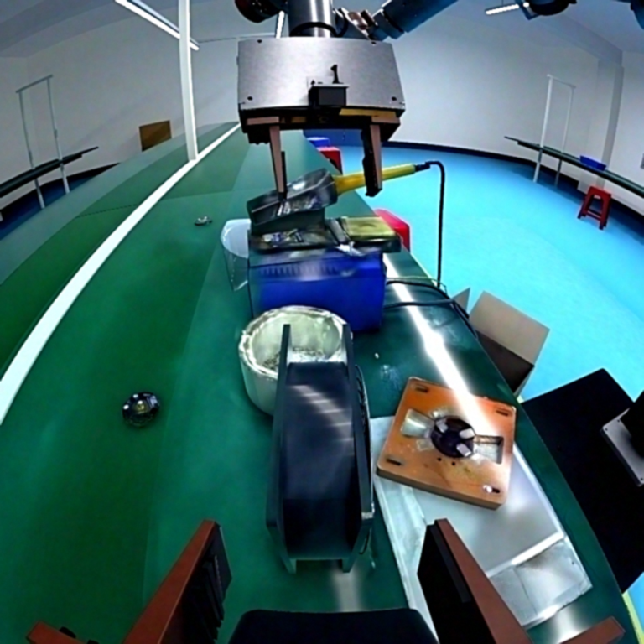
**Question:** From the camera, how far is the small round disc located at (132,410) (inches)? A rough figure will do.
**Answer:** Roughly 11 inches

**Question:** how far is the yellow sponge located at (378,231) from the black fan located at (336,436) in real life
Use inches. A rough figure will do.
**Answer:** Roughly 10 inches

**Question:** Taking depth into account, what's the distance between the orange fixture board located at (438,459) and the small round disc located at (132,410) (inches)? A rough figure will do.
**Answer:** Roughly 11 inches

